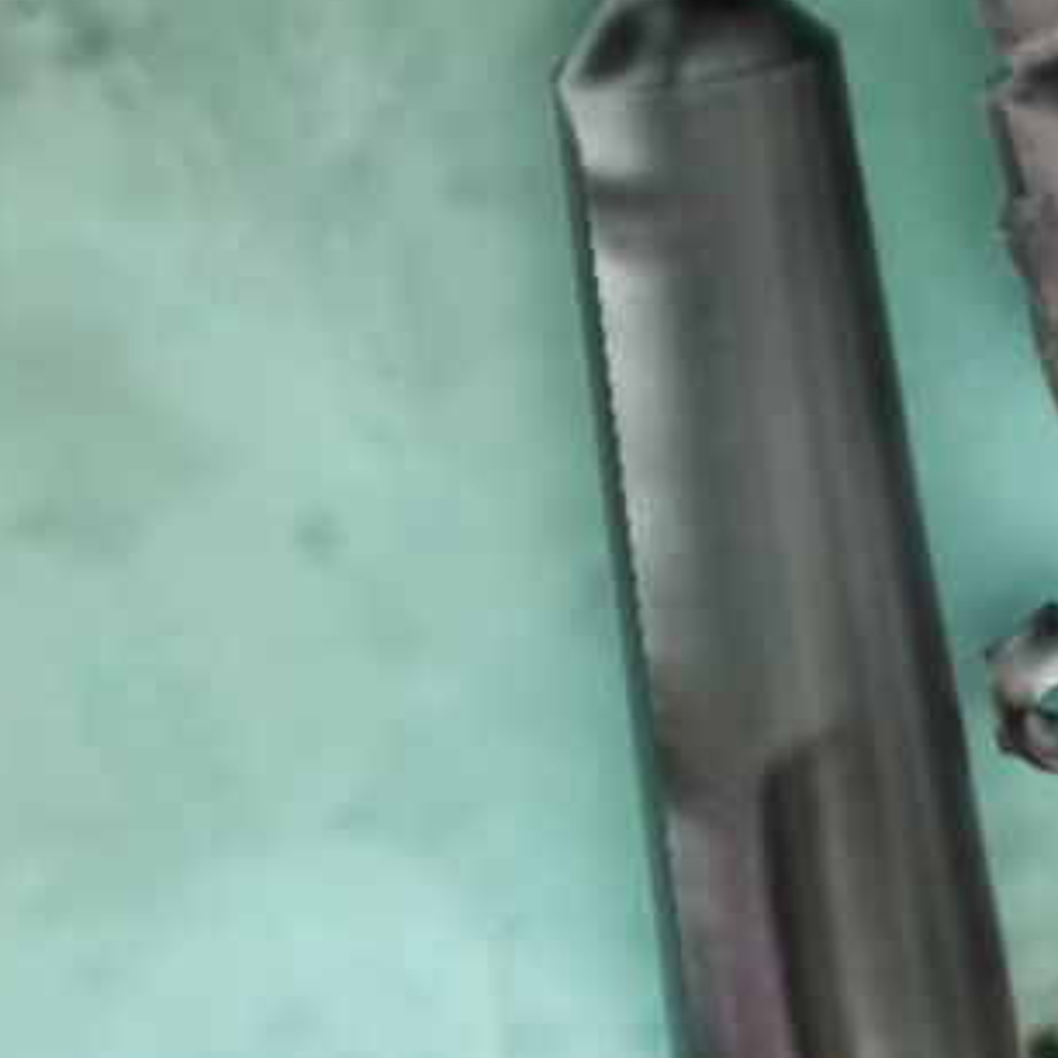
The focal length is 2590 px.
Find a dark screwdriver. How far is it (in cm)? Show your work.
Location: (696, 91)
Endpoints: (601, 527), (922, 488)
Span in pixels = sqrt((922 - 601)**2 + (527 - 488)**2) = 323 px
Actual span ~ 1.9 cm
Distance from the camera = focal length * actual span / span in pixels = 2590 * 1.9 / 323 = 15.2 cm
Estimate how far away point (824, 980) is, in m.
0.158
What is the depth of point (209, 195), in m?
0.158
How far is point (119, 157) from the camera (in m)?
0.156
